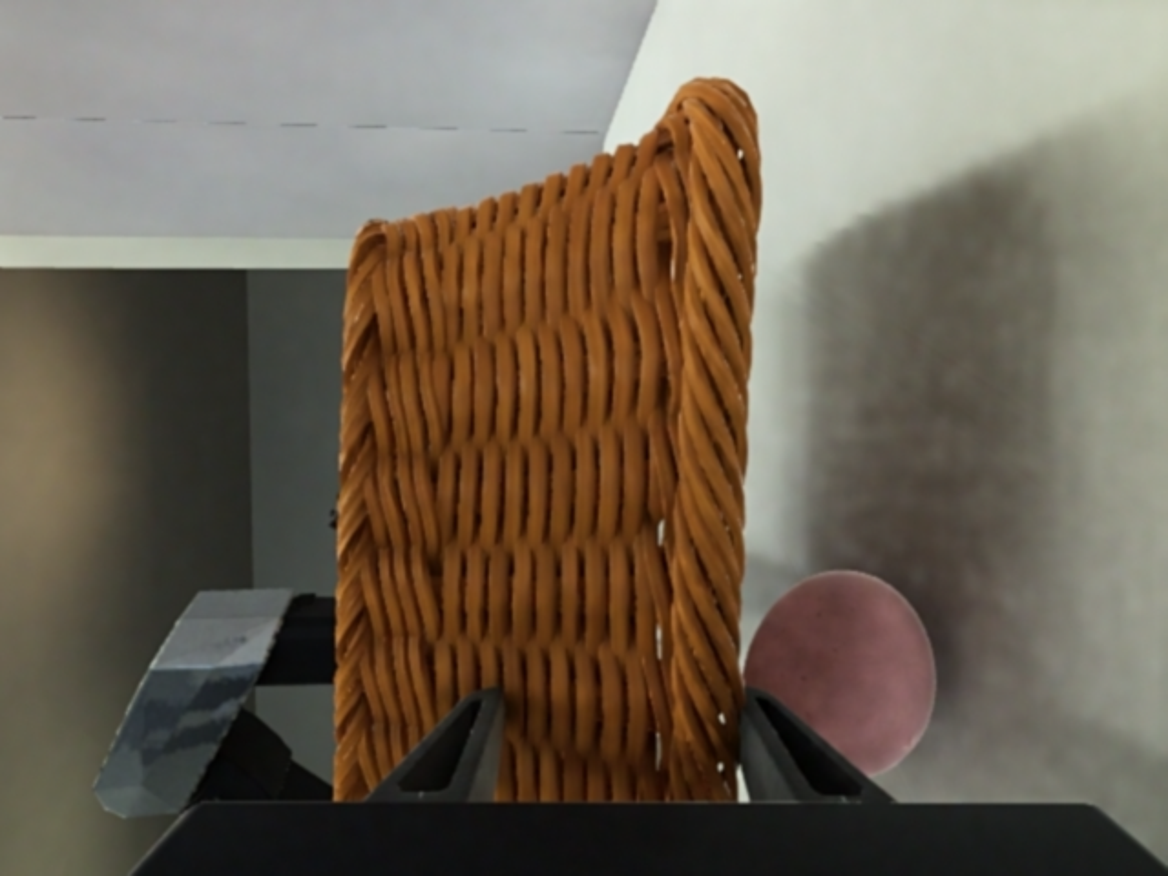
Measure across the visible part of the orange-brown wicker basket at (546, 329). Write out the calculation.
True size ~ 9.0 cm
Edge pixels: (341, 434), (748, 444)
Size in the image = sqrt((748 - 341)**2 + (444 - 434)**2) = 407 px
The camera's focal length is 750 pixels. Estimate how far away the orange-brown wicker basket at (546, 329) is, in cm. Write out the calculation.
Depth = focal length * true size / size in the image = 750 * 9.0 / 407 = 16.6 cm
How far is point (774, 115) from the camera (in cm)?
36.1
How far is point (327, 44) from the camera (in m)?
0.649
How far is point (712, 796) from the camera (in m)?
0.157
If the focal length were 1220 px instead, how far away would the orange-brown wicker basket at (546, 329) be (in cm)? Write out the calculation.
Depth = focal length * true size / size in the image = 1220 * 9.0 / 407 = 27.0 cm
